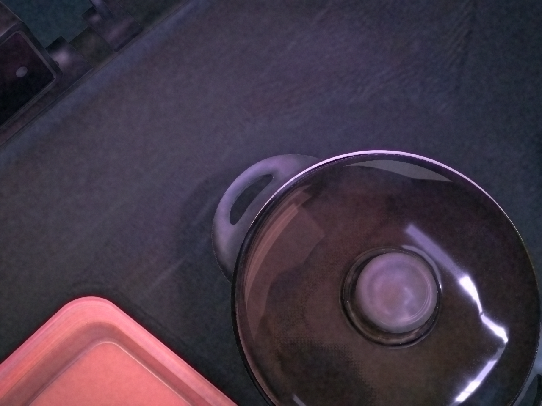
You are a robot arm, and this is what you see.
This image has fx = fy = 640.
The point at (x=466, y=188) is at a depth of 23.9 cm.
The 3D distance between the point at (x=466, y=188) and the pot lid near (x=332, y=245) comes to 5.6 cm.
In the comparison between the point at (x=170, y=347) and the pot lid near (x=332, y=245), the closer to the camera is the pot lid near (x=332, y=245).
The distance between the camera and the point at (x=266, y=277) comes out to 22.9 cm.
